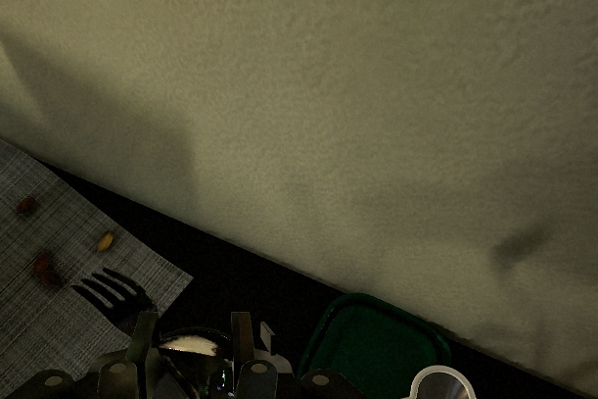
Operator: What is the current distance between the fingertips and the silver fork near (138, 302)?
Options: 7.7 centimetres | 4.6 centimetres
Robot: 4.6 centimetres
